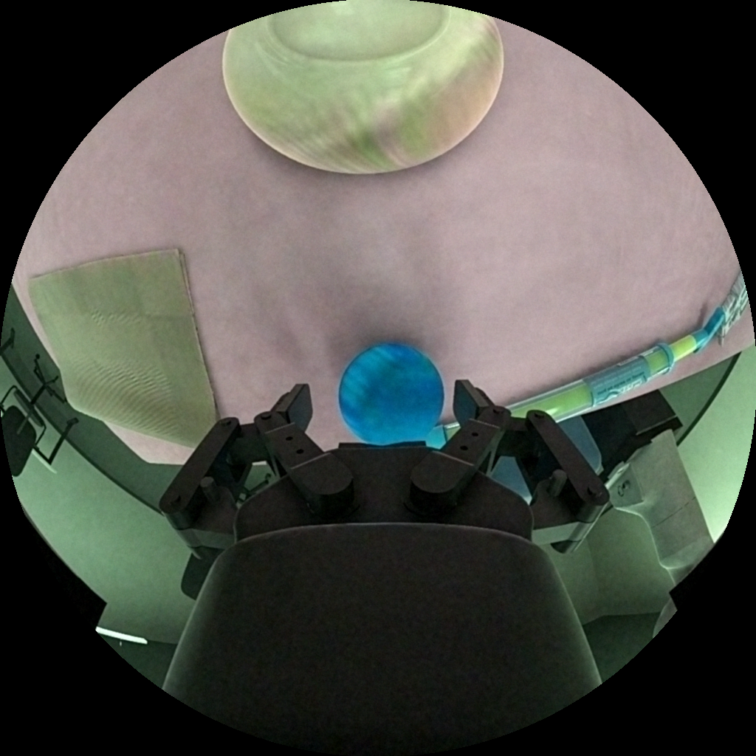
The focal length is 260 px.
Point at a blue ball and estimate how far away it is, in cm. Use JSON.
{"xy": [382, 401], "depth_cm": 12.7}
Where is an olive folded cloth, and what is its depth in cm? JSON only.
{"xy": [106, 357], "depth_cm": 16.3}
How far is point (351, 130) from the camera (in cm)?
5.5
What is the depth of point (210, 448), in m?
0.08
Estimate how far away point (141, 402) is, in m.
0.20
